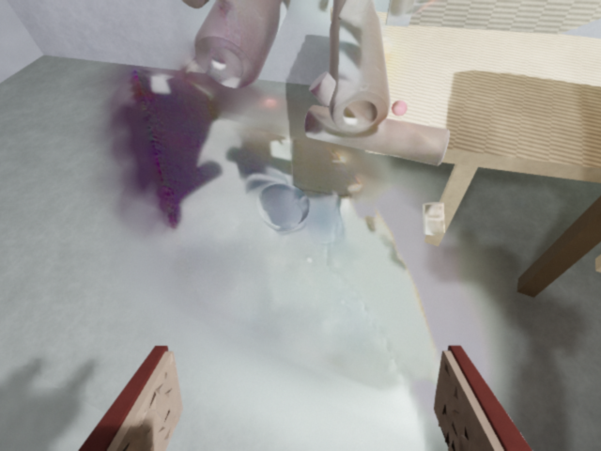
(1) How much is the distance from the surface at column 588, row 33 to the surface at column 532, row 18?
A: 22cm B: 51cm C: 14cm D: 33cm
Solution: D
(2) How much is the distance from the surface at column 586, row 211 to the surface at column 190, row 42?
A: 308cm B: 158cm
Solution: B
(3) How much is the distance from the surface at column 173, row 55 to the surface at column 293, row 49?
A: 200cm B: 59cm C: 109cm
Solution: B
(4) Who is nearer to the camera, the surface at column 532, row 18 or the surface at column 293, row 49?
A: the surface at column 532, row 18 B: the surface at column 293, row 49
Solution: A
(5) What's the depth to the surface at column 588, row 33?
A: 114cm B: 64cm C: 362cm D: 203cm
Solution: A
(6) I'd like the distance from the camera to the surface at column 173, row 55.
A: 287cm B: 94cm C: 165cm D: 501cm
Solution: C
